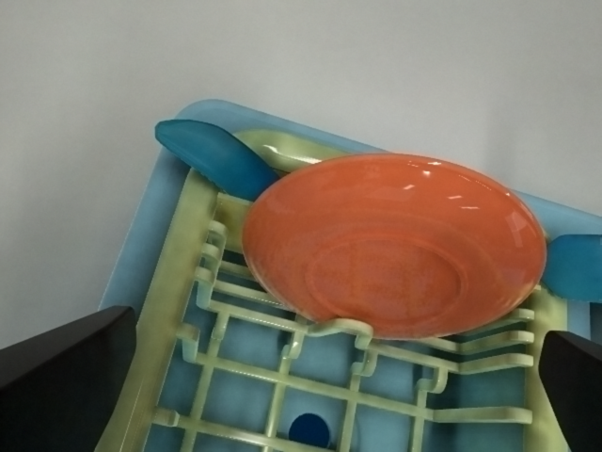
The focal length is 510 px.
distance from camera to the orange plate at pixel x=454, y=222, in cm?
14.2 cm.
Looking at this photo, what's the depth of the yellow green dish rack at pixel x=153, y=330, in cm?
14.9 cm.
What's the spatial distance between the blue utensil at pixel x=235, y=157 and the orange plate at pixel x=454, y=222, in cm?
7.2 cm.
